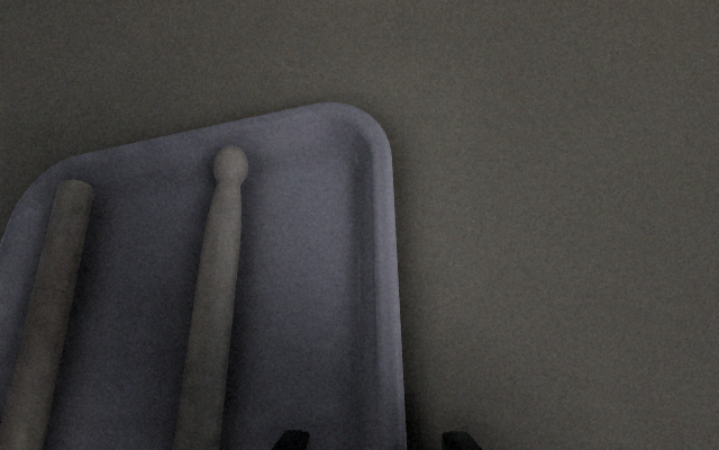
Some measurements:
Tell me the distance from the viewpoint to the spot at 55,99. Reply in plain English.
I'd estimate 260 millimetres.
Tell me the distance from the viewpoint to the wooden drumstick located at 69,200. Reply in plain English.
I'd estimate 189 millimetres.
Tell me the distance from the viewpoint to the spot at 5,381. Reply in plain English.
I'd estimate 180 millimetres.
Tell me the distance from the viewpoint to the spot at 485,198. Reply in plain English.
I'd estimate 152 millimetres.
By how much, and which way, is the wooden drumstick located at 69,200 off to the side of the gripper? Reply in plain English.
Approximately 139 millimetres to the left.
